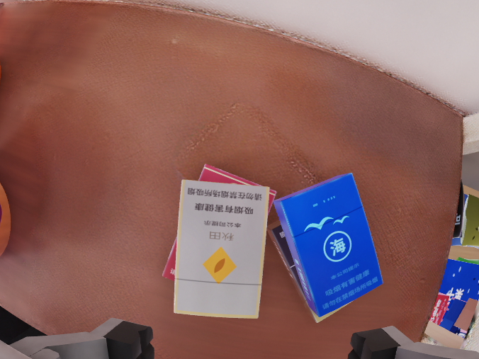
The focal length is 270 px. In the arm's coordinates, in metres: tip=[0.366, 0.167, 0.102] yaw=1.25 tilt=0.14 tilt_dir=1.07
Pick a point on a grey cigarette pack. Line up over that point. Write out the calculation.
Grey cigarette pack: at (227, 268)
Going straight down, the gripper lands at: (235, 281)
Error right in the image: about -0.005 m
Error up in the image: about 0.009 m
Image right, in the arm's axes = (cos(yaw), sin(yaw)) = (cos(1.25), sin(1.25)) = (0.315, 0.949)
Image up, in the arm's axes = (-sin(yaw), cos(yaw)) = (-0.949, 0.315)
Move = error right * image right + error up * image up = -0.005 * (0.315, 0.949) + 0.009 * (-0.949, 0.315) = (-0.010, -0.002) m
New position = tip + move = (0.366, 0.167) + (-0.010, -0.002) = (0.356, 0.165) m
Distance to move = sqrt((-0.010)^2 + (-0.002)^2) = 0.010 m
Lined up before moving (within 0.02 m)? 0.010 < 0.02, so yes
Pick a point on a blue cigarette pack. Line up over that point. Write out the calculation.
Blue cigarette pack: at (331, 247)
Going straight down, the gripper lands at: (235, 281)
Error right in the image: about 0.064 m
Error up in the image: about 0.021 m
Image right, in the arm's axes = (cos(yaw), sin(yaw)) = (cos(1.25), sin(1.25)) = (0.315, 0.949)
Image up, in the arm's axes = (-sin(yaw), cos(yaw)) = (-0.949, 0.315)
Move = error right * image right + error up * image up = 0.064 * (0.315, 0.949) + 0.021 * (-0.949, 0.315) = (0.000, 0.067) m
New position = tip + move = (0.366, 0.167) + (0.000, 0.067) = (0.366, 0.234) m
Distance to move = sqrt(0.000^2 + 0.067^2) = 0.067 m
Lined up before moving (within 0.02 m)? 0.067 >= 0.02, so no
